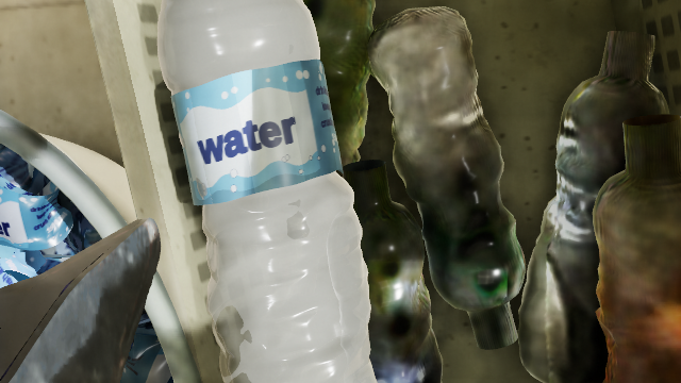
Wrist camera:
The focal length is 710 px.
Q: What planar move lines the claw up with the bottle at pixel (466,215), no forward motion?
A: 5.1 centimeters to the right / 13.5 centimeters down
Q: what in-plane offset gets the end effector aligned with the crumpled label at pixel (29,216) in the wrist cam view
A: 20.9 centimeters to the left / 13.5 centimeters down
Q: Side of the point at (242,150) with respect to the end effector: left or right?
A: left
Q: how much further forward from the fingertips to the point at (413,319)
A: 23.4 centimeters
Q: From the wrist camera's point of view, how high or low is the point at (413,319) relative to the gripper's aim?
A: 19.6 centimeters down
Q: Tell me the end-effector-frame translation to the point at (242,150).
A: 7.2 centimeters to the left / 7.6 centimeters down / 20.7 centimeters forward
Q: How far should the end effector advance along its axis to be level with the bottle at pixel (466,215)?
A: 25.4 centimeters
